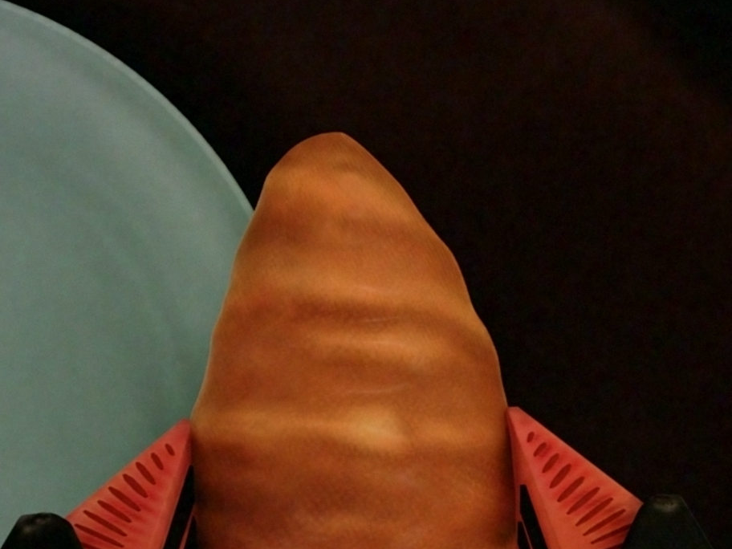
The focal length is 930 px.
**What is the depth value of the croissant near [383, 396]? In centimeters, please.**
Roughly 17.4 centimeters from the viewpoint.

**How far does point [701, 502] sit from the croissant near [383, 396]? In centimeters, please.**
Approximately 14.2 centimeters.

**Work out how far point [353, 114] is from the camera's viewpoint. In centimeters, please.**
Point [353, 114] sits about 27.9 centimeters away.

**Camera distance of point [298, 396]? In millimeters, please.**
It's about 174 millimeters away.

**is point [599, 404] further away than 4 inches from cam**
Yes

